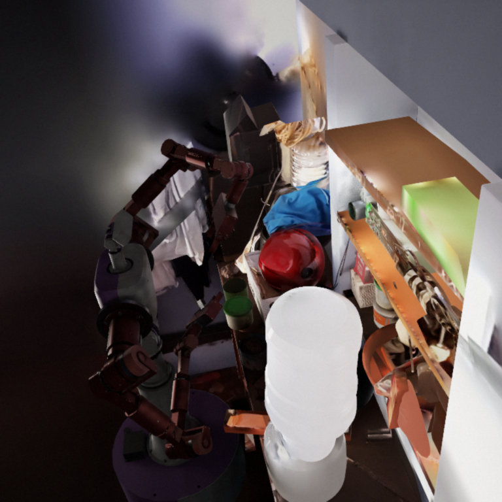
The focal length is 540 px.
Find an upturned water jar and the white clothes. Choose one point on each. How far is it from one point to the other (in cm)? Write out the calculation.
Upturned water jar: at (301, 350), depth ≈ 117.7 cm
White clothes: at (187, 239), depth ≈ 242.4 cm
Offset across the image ≈ 48.1 cm
Depth offset = 242.4 − 117.7 = 124.7 cm
Distance = √(offset across the image² + depth offset²) = √(48.1² + 124.7²) = 133.7 cm
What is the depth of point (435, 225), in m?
1.028
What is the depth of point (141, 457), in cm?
229.2
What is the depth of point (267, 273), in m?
2.027
